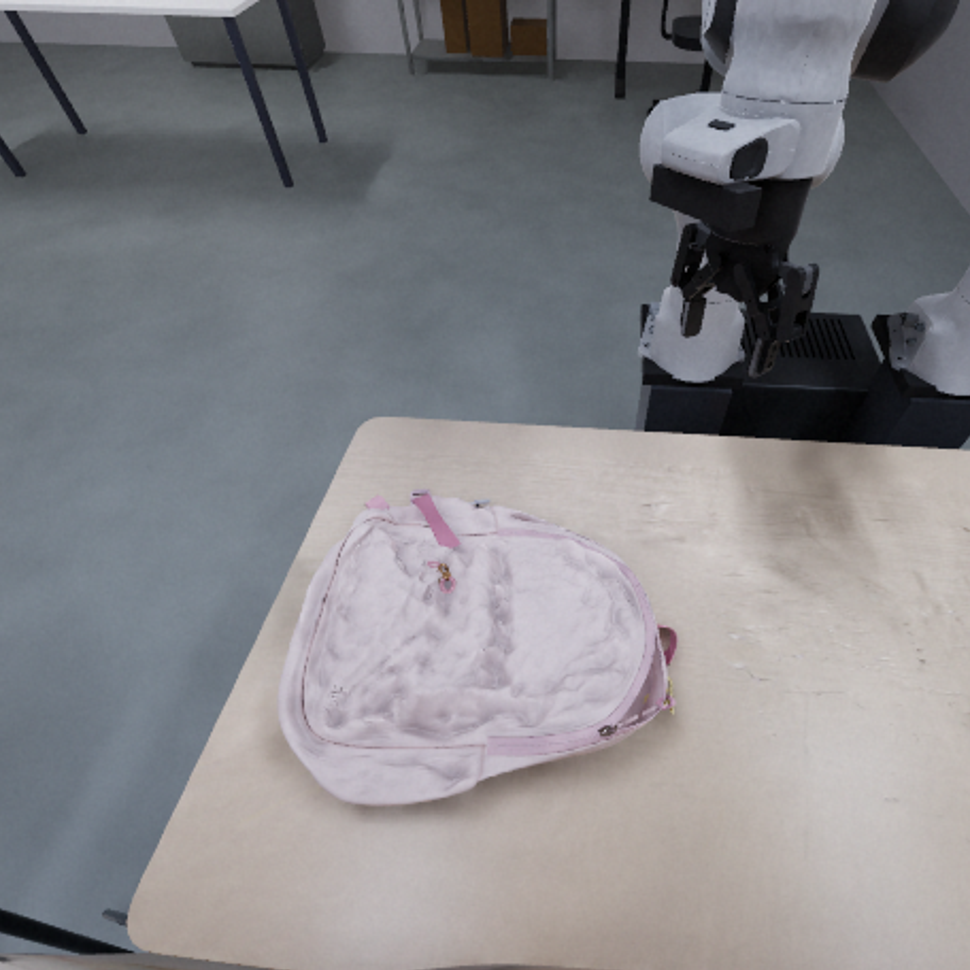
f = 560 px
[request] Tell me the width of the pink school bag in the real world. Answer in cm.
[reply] approx. 40.8 cm
